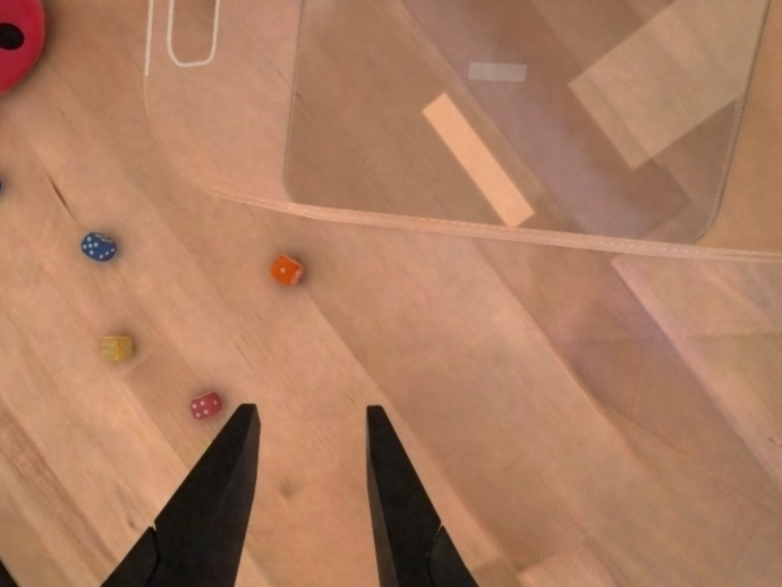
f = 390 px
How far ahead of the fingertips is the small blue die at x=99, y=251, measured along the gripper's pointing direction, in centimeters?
15.4
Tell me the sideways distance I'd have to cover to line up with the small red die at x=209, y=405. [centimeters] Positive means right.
-7.6
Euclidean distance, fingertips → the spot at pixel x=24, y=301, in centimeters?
28.3
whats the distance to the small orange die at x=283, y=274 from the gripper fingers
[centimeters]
13.4
